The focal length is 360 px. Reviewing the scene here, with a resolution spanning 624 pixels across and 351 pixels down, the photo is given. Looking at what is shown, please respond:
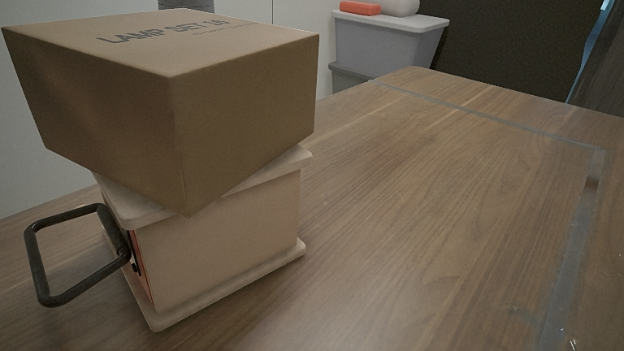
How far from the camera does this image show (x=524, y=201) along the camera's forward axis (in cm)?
45.6

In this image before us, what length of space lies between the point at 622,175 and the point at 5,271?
2.492 ft

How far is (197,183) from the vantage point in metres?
0.215

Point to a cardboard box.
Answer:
(106, 104)

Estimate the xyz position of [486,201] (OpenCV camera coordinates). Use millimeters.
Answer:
(219, 32, 453)

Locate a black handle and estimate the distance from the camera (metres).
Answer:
(130, 245), 0.266 metres

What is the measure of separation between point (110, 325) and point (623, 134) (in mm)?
842

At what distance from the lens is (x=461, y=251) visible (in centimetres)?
37.3

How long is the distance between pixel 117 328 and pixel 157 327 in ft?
0.110

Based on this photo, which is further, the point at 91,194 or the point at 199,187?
the point at 91,194

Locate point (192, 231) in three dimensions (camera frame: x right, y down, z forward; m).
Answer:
(-0.086, 0.040, 0.262)

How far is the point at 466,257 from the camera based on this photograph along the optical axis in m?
0.365

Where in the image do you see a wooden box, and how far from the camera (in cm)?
(259, 214), 29.9 cm

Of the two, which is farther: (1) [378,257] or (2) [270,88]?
(1) [378,257]

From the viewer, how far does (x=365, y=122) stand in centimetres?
63.7

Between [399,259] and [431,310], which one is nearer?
[431,310]

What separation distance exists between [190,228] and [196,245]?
0.059 ft

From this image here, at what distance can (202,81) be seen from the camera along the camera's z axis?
19.2cm

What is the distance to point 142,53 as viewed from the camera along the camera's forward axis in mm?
204

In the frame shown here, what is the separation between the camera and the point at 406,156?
1.770 feet
